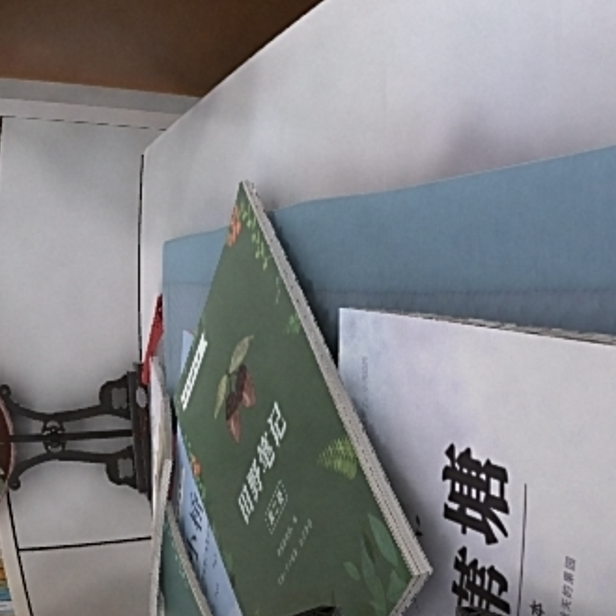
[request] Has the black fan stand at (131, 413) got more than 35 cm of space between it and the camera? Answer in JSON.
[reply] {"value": true}
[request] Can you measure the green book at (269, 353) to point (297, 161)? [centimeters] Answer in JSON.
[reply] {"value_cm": 10}
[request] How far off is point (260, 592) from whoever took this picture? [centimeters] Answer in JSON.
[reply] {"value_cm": 27}
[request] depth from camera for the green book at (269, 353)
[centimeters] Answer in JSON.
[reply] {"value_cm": 26}
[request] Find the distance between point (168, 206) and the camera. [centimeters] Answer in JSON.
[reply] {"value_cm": 53}
